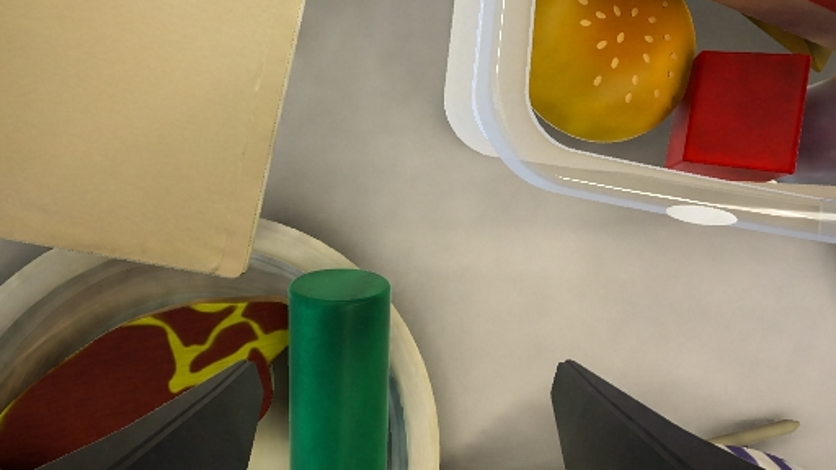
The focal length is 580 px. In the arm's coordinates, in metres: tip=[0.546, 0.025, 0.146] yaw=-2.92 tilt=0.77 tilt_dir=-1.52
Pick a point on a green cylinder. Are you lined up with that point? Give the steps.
Green cylinder: pixel (360, 302)
Where the gripper would land, going straight down: (381, 329)
Gap right in the image ~ -0.006 m
Gap up in the image ~ 0.009 m
Image right, in the arm's axes = (cos(yaw), sin(yaw)) = (cos(-2.92), sin(-2.92)) = (-0.976, -0.220)
Image up, in the arm's axes = (-sin(yaw), cos(yaw)) = (0.220, -0.976)
Move = gap right * image right + gap up * image up = -0.006 * (-0.976, -0.220) + 0.009 * (0.220, -0.976) = (0.008, -0.007) m
New position = tip + move = (0.546, 0.025) + (0.008, -0.007) = (0.554, 0.018) m
Length of the move = sqrt(0.008**2 + (-0.007)**2) = 0.011 m
Lined up (within 0.02 m)? 0.011 < 0.02, so yes
